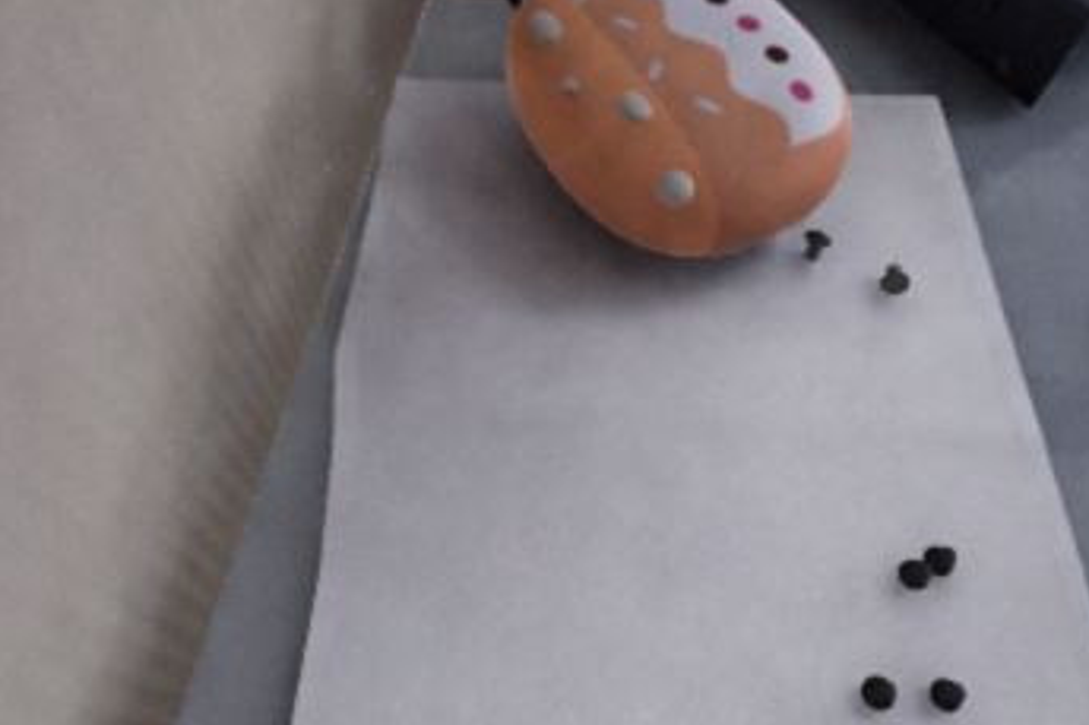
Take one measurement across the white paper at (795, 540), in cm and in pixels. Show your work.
Actual size ≈ 13.0 cm
Opposite edges: (326, 522), (1076, 551)
Apparent size = √((1076 - 326)² + (551 - 522)²) = 751 px
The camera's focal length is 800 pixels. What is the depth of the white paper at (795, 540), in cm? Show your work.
Distance from the camera = focal length · actual size / apparent size = 800 · 13.0 / 751 = 13.8 cm
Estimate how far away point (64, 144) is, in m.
0.108
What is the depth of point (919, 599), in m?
0.134
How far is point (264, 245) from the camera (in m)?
0.174
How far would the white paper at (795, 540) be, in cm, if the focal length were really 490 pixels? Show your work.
Distance from the camera = focal length · actual size / apparent size = 490 · 13.0 / 751 = 8.5 cm
